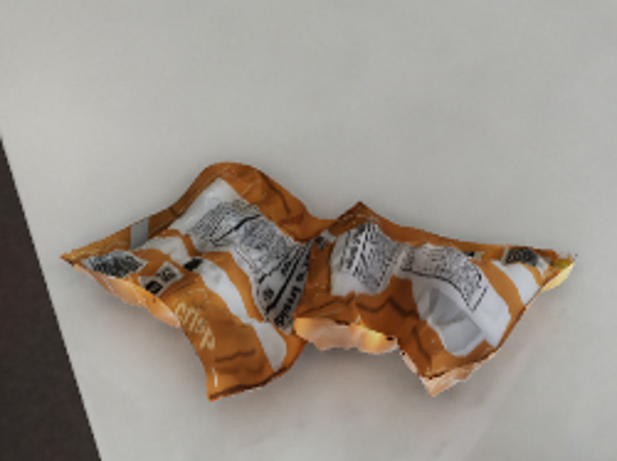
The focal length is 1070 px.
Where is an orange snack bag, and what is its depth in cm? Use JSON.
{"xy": [460, 329], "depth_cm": 55.9}
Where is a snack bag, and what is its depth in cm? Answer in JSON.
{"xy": [223, 232], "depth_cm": 64.1}
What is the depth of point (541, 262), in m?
0.598
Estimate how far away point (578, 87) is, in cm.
71.7
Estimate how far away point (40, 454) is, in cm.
142.4
